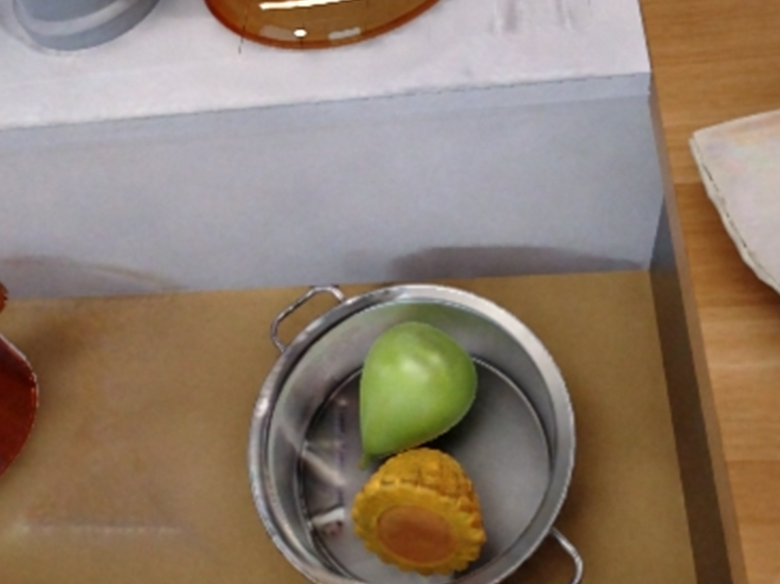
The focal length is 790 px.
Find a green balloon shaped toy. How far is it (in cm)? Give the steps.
Pixel: (412, 367)
Edges: (417, 445), (420, 324)
Apparent span = √((420 − 417)² + (445 − 324)²) = 121 px
Actual span ≈ 3.6 cm
Depth = focal length × actual span ÷ apparent span = 790 × 3.6 ÷ 121 = 23.5 cm
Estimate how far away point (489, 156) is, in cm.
22.8
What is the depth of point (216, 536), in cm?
25.5
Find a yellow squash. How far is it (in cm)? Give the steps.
Pixel: (418, 497)
Edges: (383, 466), (458, 570)
Apparent span = √((458 − 383)² + (570 − 466)²) = 128 px
Actual span ≈ 3.7 cm
Depth = focal length × actual span ÷ apparent span = 790 × 3.7 ÷ 128 = 22.8 cm
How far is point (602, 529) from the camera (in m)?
0.236
